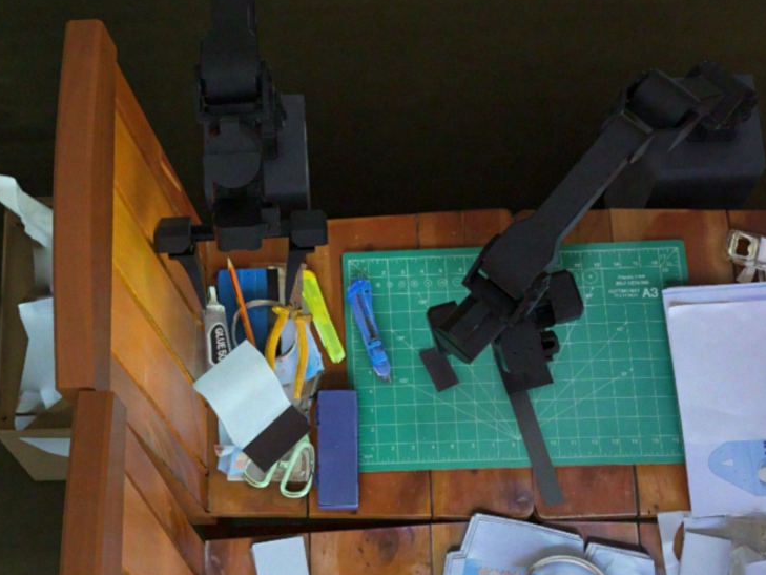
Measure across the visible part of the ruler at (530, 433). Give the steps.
Physical size ≈ 15.0 cm
Edges: (517, 392), (555, 504)
Size in the image = √((555 − 517)² + (504 − 392)²) = 118 px
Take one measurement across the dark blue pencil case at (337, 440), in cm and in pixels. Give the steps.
Physical size ≈ 15.4 cm
Edges: (337, 389), (337, 509)
Size in the image = 509 − 389 = 120 px
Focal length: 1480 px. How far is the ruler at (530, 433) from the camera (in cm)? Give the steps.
Depth = focal length × physical size ÷ size in the image = 1480 × 15.0 ÷ 118 = 188.1 cm
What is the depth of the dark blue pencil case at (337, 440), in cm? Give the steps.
Depth = focal length × physical size ÷ size in the image = 1480 × 15.4 ÷ 120 = 189.9 cm
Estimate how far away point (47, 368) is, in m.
2.084
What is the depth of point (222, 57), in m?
1.531
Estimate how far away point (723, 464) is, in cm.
183.4
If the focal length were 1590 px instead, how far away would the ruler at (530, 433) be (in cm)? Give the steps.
Depth = focal length × physical size ÷ size in the image = 1590 × 15.0 ÷ 118 = 202.1 cm
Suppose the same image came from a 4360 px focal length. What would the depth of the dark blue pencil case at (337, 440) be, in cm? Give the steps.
Depth = focal length × physical size ÷ size in the image = 4360 × 15.4 ÷ 120 = 559.5 cm
